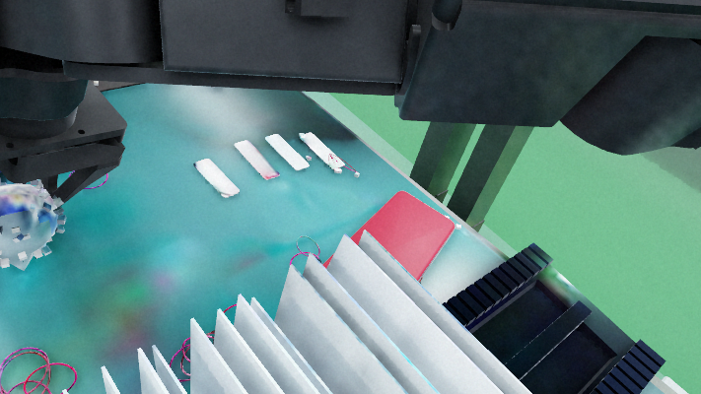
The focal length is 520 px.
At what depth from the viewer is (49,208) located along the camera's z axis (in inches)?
14.09

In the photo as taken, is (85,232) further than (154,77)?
Yes

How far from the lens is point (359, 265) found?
0.30 meters

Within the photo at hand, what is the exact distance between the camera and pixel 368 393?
10.62 inches

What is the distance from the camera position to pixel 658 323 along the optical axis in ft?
5.63

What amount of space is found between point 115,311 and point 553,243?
1757 mm

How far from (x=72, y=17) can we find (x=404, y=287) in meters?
0.21

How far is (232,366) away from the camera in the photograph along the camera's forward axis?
264 millimetres

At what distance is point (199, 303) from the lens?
425mm

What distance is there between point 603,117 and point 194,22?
19.1 centimetres

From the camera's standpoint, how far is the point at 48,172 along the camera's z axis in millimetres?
312

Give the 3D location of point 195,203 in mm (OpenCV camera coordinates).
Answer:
(-149, 6, 504)

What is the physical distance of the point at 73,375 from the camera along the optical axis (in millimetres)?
362

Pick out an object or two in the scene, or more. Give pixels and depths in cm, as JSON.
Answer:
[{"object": "white rectangular bar", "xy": [289, 151], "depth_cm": 58.8}]

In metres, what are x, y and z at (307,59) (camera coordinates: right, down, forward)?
(-0.018, -0.057, 0.217)

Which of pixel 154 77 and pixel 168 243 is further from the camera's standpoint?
pixel 168 243

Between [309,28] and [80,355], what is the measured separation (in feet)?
0.99

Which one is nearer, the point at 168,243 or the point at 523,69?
the point at 523,69
